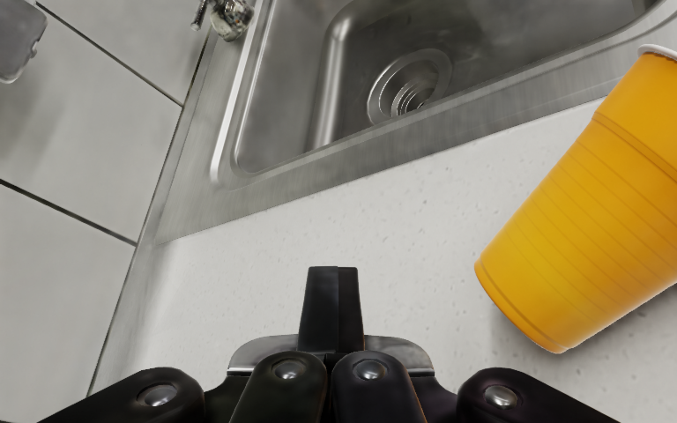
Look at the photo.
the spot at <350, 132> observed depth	0.67 m.
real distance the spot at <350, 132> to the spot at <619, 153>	0.48 m.
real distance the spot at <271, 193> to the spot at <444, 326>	0.22 m.
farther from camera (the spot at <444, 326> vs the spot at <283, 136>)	The spot at <283, 136>.
